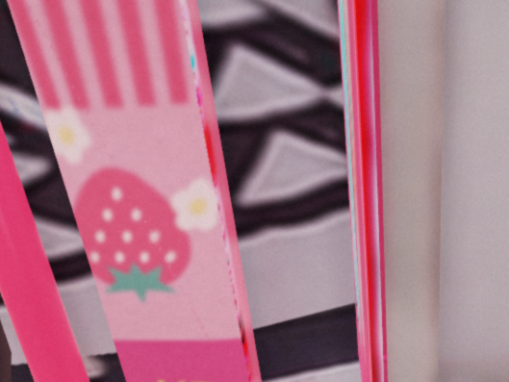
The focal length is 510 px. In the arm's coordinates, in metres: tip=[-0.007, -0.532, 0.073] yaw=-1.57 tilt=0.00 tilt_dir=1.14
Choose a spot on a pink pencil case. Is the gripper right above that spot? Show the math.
Pink pencil case: pixel (156, 205)
Spot straight below the gripper: (312, 124)
Error right in the image ~ -0.043 m
Error up in the image ~ -0.018 m
Image right, in the arm's axes = (cos(yaw), sin(yaw)) = (cos(-1.57), sin(-1.57)) = (0.001, -1.000)
Image up, in the arm's axes = (-sin(yaw), cos(yaw)) = (1.000, 0.001)
Move = error right * image right + error up * image up = -0.043 * (0.001, -1.000) + (-0.018) * (1.000, 0.001) = (-0.018, 0.043) m
Goal = tip + move = (-0.007, -0.532) + (-0.018, 0.043) = (-0.025, -0.489) m
Distance to move = sqrt((-0.018)**2 + 0.043**2) = 0.047 m
Lined up (within 0.02 m)? 0.047 >= 0.02, so no
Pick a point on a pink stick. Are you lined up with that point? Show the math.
Pink stick: pixel (42, 333)
Spot straight below the gripper: (312, 124)
Error right in the image ~ -0.086 m
Error up in the image ~ -0.066 m
Image right, in the arm's axes = (cos(yaw), sin(yaw)) = (cos(-1.57), sin(-1.57)) = (0.001, -1.000)
Image up, in the arm's axes = (-sin(yaw), cos(yaw)) = (1.000, 0.001)
Move = error right * image right + error up * image up = -0.086 * (0.001, -1.000) + (-0.066) * (1.000, 0.001) = (-0.066, 0.086) m
Goal = tip + move = (-0.007, -0.532) + (-0.066, 0.086) = (-0.073, -0.446) m
Distance to move = sqrt((-0.066)**2 + 0.086**2) = 0.108 m
Lined up (within 0.02 m)? 0.108 >= 0.02, so no
